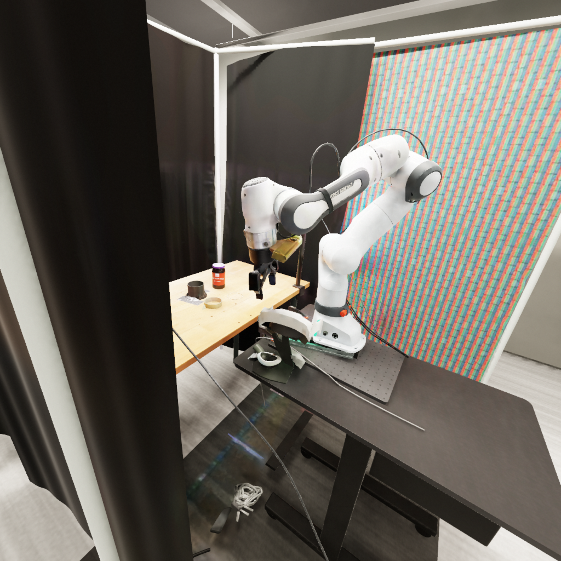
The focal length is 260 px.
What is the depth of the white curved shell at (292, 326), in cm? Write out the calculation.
Physical size: about 19.1 cm
Edges: (258, 317), (315, 333)
Size in the image = sqrt((315 - 258)^2 + (333 - 317)^2) = 59 px
Depth = focal length * physical size / size in the image = 260 * 19.1 / 59 = 84.2 cm
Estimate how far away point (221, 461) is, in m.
1.42
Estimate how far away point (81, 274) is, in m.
0.42
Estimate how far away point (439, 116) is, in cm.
128.4
